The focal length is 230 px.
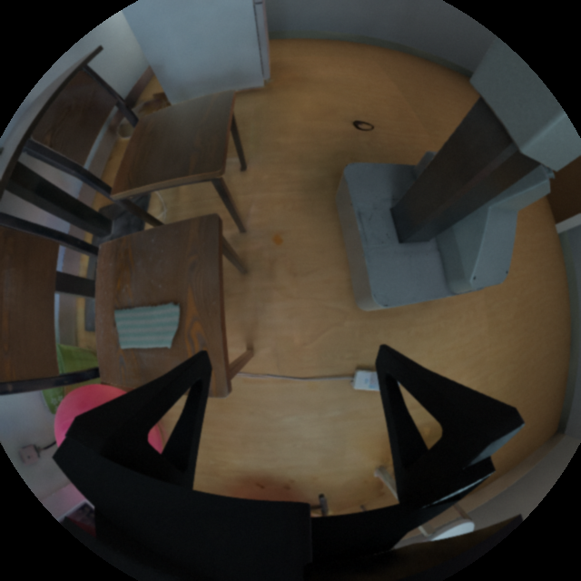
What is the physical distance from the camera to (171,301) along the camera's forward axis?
429 millimetres

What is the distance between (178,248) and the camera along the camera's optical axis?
17.47 inches

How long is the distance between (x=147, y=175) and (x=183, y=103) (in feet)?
1.052

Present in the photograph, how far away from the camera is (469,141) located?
248 mm

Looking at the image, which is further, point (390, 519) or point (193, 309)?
point (193, 309)

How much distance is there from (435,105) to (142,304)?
2.061 metres

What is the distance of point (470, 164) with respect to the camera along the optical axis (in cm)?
27.0

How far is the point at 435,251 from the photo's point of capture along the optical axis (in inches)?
24.59

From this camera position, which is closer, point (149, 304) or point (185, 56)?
point (149, 304)

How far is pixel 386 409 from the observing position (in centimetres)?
9.2

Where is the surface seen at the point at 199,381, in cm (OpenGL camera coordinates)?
(-4.5, -4.5, -9.9)

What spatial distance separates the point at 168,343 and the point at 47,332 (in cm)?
29.8

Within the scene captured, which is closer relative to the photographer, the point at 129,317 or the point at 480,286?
the point at 129,317

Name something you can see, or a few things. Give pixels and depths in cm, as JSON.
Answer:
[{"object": "wooden chair", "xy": [174, 138], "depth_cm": 49.4}, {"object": "striped cloth", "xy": [159, 333], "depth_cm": 41.5}]

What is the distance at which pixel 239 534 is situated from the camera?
0.023m

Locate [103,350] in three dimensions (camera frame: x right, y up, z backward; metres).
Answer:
(-0.472, -0.152, -0.417)

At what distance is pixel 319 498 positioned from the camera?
0.714 metres
